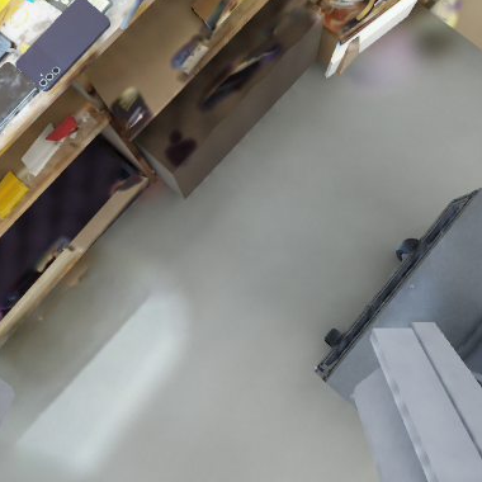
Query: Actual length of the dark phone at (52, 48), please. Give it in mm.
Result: Approx. 157 mm.
